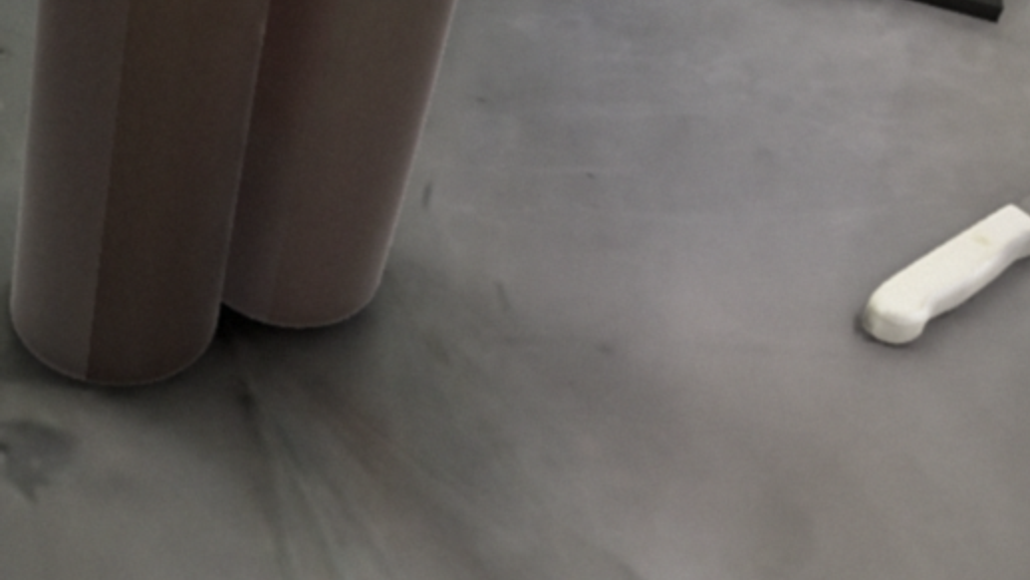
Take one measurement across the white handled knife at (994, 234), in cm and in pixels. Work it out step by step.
True size ≈ 1.8 cm
Opposite edges: (984, 219), (1011, 260)
Size in the image = √((1011 − 984)² + (260 − 219)²) = 49 px
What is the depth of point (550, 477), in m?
0.698
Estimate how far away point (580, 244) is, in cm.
78.5
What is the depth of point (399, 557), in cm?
65.9
